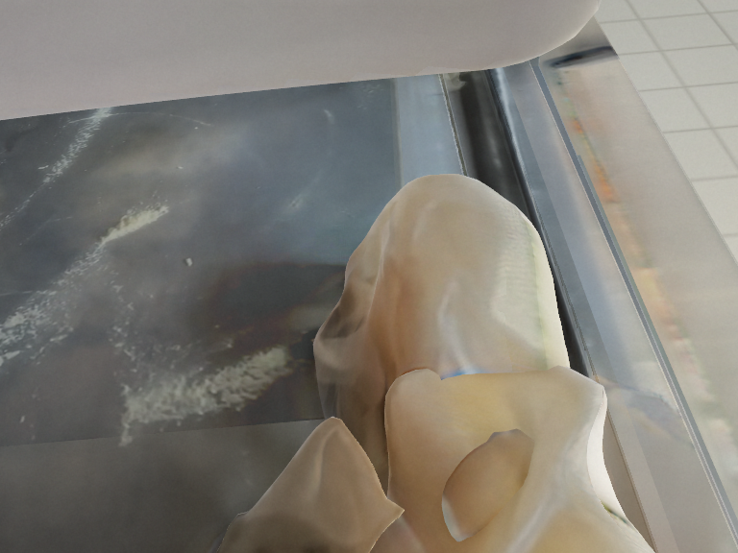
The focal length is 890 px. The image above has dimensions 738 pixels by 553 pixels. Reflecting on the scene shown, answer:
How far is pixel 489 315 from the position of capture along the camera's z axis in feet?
1.287

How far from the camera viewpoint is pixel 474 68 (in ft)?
0.539

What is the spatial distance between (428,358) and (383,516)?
74mm

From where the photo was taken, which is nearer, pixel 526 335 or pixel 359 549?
pixel 359 549

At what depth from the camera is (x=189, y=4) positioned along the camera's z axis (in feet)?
0.479

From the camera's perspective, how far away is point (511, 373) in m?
0.376

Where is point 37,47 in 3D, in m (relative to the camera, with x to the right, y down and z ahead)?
(-0.056, -0.039, 0.148)

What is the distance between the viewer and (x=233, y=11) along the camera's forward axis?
5.81 inches

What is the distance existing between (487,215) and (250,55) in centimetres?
30.6

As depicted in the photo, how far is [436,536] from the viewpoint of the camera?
36.2 centimetres

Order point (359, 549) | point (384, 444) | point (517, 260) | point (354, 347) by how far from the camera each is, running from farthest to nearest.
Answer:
1. point (354, 347)
2. point (517, 260)
3. point (384, 444)
4. point (359, 549)

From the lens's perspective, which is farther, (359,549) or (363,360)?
(363,360)

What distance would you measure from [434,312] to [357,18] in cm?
25.8

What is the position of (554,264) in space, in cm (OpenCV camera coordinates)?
(12.4, -0.8, 59.1)

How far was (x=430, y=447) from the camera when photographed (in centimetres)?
37.5

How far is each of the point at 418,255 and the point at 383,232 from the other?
49mm

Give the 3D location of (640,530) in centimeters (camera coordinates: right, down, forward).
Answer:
(13.6, 12.8, 44.6)

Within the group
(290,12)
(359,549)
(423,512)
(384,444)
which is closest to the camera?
(290,12)

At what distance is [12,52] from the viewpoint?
0.148 meters

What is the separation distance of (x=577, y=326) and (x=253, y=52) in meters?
0.424

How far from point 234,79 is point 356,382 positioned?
288 mm

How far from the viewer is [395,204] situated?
0.480m

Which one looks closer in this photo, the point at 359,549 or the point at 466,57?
the point at 466,57
